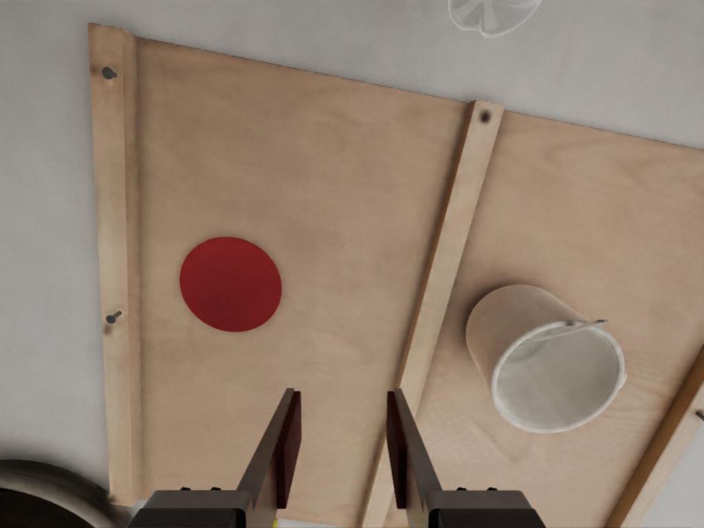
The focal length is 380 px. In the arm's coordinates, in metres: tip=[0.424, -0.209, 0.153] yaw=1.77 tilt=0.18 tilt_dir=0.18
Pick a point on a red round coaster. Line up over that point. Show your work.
Red round coaster: pixel (229, 280)
Where the gripper would land: (348, 281)
Gap right in the picture ≈ -0.103 m
Gap up in the picture ≈ 0.002 m
Picture right, in the arm's axes = (cos(yaw), sin(yaw)) = (cos(1.77), sin(1.77)) = (-0.198, 0.980)
Picture up, in the arm's axes = (-sin(yaw), cos(yaw)) = (-0.980, -0.198)
Move = gap right * picture right + gap up * picture up = -0.103 * (-0.198, 0.980) + 0.002 * (-0.980, -0.198) = (0.018, -0.101) m
New position = tip + move = (0.424, -0.209) + (0.018, -0.101) = (0.442, -0.310) m
Distance to move = sqrt(0.018^2 + (-0.101)^2) = 0.103 m
Lined up before moving (within 0.02 m)? 0.103 >= 0.02, so no
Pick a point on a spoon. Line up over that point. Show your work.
Spoon: pixel (584, 326)
Where the gripper would land: (348, 281)
Gap right in the picture ≈ 0.141 m
Gap up in the picture ≈ 0.011 m, ignoring height (the point only appears below the landing spot because of the viewpoint)
Picture right, in the arm's axes = (cos(yaw), sin(yaw)) = (cos(1.77), sin(1.77)) = (-0.198, 0.980)
Picture up, in the arm's axes = (-sin(yaw), cos(yaw)) = (-0.980, -0.198)
Move = gap right * picture right + gap up * picture up = 0.141 * (-0.198, 0.980) + 0.011 * (-0.980, -0.198) = (-0.039, 0.136) m
New position = tip + move = (0.424, -0.209) + (-0.039, 0.136) = (0.385, -0.073) m
Distance to move = sqrt((-0.039)^2 + 0.136^2) = 0.141 m
Lined up before moving (within 0.02 m)? 0.141 >= 0.02, so no
